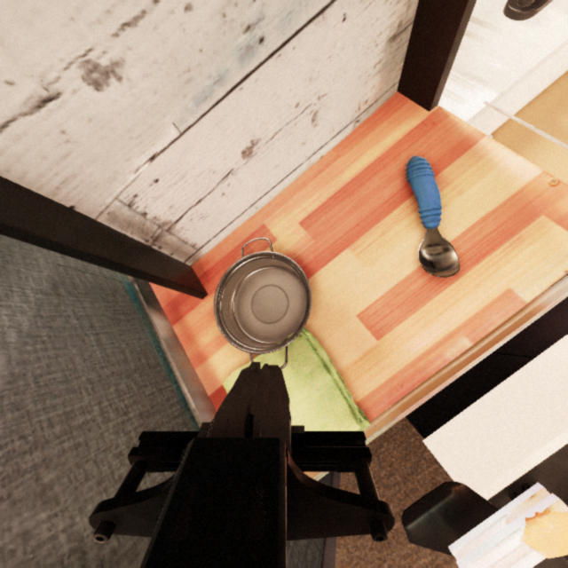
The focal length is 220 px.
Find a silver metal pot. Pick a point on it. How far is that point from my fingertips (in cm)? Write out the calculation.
Where the fingertips would meet: at (260, 379), depth ≈ 13.3 cm
Silver metal pot: at (275, 299), depth ≈ 23.7 cm
Ahead = object depth - fingertip depth = 23.7 - 13.3 = 10.4 cm
Right of the fingertips ≈ 0.5 cm
Down from the fingertips ≈ -4.1 cm
Total distance = sqrt(ahead^2 + right^2 + down^2) = sqrt(10.4^2 + 0.5^2 + (-4.1)^2) = 11.2 cm
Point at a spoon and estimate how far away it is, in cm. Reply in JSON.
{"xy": [435, 256], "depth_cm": 20.8}
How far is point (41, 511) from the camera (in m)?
0.121
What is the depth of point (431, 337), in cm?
19.6
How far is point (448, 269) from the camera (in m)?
0.200
